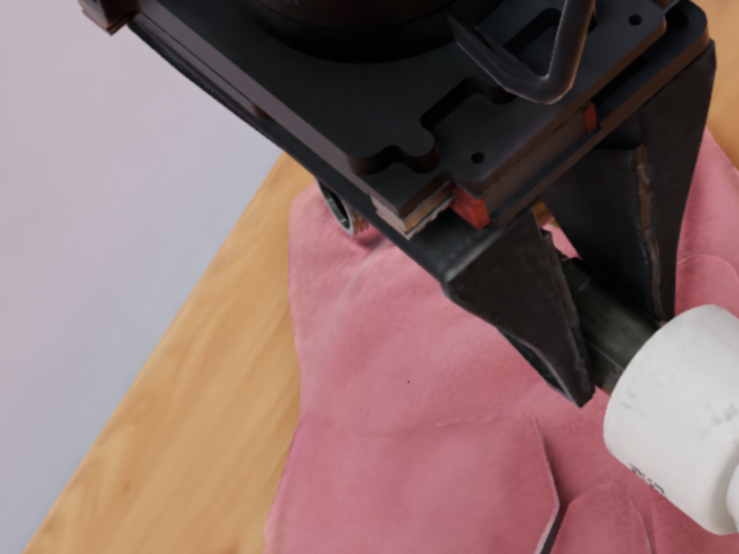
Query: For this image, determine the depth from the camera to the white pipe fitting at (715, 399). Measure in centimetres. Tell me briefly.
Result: It's 53.7cm away.
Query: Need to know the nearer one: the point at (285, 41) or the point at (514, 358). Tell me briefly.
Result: The point at (285, 41) is nearer.
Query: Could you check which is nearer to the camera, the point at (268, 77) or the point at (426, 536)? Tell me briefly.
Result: The point at (268, 77) is the nearer one.
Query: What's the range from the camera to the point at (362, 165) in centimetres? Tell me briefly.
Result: The point at (362, 165) sits about 49.4cm away.
